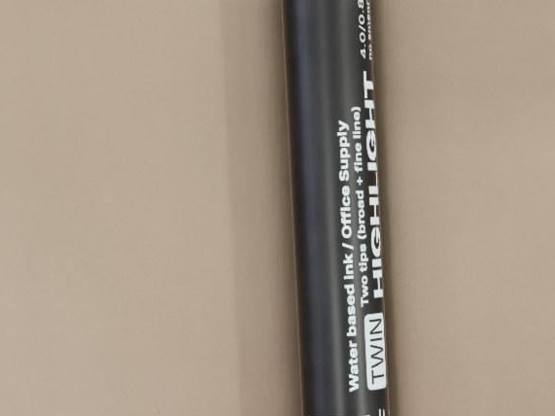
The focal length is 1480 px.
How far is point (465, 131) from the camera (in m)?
0.181
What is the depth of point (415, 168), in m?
0.182
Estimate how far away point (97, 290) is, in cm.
18.5
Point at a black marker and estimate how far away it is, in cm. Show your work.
Pixel: (316, 129)
Endpoints: (293, 252), (381, 248)
Size in pixels = √((381 - 293)² + (252 - 248)²) = 88 px
True size ≈ 1.0 cm
Distance = focal length · true size / size in pixels = 1480 · 1.0 / 88 = 16.8 cm
